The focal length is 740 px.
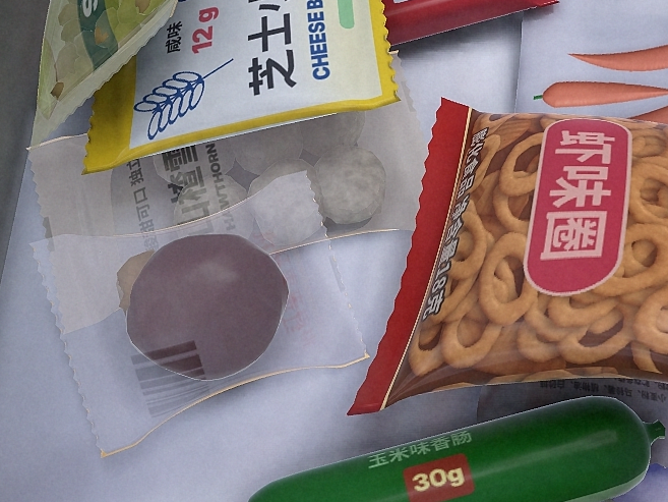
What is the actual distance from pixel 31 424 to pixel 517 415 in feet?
0.36

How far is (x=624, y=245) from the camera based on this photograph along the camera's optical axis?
124 mm

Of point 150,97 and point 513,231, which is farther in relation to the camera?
point 150,97

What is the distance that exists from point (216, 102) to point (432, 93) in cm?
6.6

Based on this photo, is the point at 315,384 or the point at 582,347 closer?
the point at 582,347

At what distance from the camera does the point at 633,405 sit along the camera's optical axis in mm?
165

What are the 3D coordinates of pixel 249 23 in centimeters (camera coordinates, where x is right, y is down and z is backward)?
(-2.0, -5.5, -18.2)

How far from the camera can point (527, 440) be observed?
14.7cm

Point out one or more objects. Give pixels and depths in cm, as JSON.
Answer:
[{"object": "green raisin pack", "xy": [108, 25], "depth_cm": 16.4}, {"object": "clear pack", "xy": [142, 327], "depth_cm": 15.8}, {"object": "shrimp ring snack bag", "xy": [567, 225], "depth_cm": 12.9}, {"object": "green sausage", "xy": [425, 498], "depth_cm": 14.5}]

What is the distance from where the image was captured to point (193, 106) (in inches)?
7.02

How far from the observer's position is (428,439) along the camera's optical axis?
0.510 ft

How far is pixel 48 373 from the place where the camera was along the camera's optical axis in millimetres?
184

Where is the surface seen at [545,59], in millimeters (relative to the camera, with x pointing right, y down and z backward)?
(58, -53, -200)

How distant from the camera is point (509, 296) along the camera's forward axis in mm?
126

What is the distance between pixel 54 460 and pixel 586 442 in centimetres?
11.8

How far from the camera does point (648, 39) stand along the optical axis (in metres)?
0.19

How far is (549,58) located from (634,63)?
0.02 m
